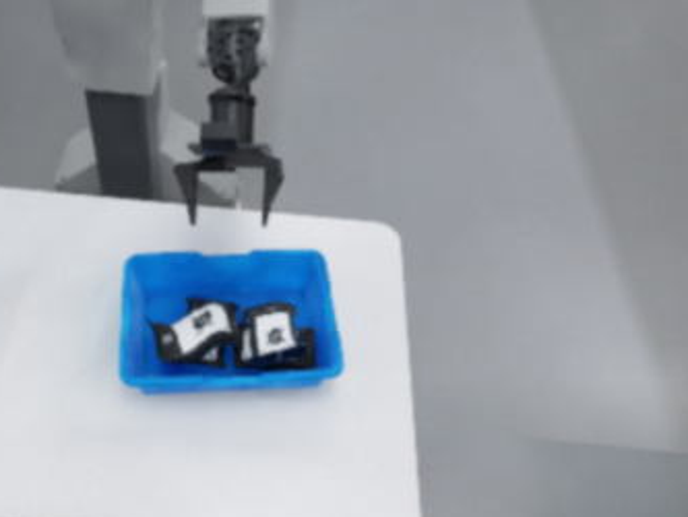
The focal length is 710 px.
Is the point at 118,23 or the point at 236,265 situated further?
the point at 118,23

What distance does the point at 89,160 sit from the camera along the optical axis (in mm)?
1786

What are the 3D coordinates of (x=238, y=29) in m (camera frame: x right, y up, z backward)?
(-0.135, 0.286, -0.882)

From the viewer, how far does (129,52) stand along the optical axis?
1.304 metres

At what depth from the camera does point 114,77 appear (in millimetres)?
1344

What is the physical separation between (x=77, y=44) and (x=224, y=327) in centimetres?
64.7

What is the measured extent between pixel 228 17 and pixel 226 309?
423 mm

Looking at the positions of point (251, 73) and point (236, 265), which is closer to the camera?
point (251, 73)

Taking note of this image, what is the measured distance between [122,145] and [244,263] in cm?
54.5

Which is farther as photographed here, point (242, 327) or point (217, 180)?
point (217, 180)

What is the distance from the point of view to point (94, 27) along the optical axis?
1262 millimetres

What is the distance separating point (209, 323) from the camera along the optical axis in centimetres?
103.8

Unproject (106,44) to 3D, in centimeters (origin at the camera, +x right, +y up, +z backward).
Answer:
(-44.8, 39.9, -128.9)

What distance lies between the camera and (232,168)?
91.8 cm

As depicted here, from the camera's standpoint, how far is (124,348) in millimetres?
976

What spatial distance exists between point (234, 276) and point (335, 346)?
0.733 ft

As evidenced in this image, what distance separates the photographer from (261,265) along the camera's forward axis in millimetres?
1142
